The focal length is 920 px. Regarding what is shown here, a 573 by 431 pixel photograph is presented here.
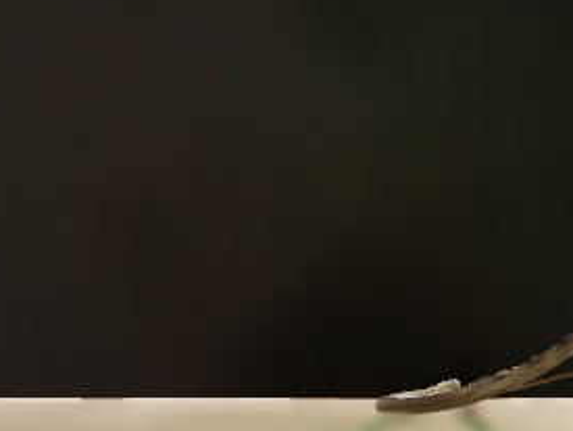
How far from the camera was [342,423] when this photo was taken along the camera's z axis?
41.1cm

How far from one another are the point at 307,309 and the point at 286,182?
0.065 metres

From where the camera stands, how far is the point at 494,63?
0.474m

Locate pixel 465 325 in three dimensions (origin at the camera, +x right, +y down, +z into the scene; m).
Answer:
(0.093, 0.057, 0.468)

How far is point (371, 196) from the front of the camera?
470mm

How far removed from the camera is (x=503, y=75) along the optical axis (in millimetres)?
474

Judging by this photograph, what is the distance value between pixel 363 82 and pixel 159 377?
0.181m

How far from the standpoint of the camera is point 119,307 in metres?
0.465

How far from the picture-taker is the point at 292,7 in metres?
0.478

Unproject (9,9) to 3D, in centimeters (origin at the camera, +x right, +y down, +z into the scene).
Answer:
(-12.9, -9.6, 46.4)

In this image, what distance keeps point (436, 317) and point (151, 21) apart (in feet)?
0.671

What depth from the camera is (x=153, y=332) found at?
0.465 meters

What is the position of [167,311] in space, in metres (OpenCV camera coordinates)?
(-0.058, 0.048, 0.466)

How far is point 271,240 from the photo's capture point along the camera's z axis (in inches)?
18.49

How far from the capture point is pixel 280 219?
0.470 m
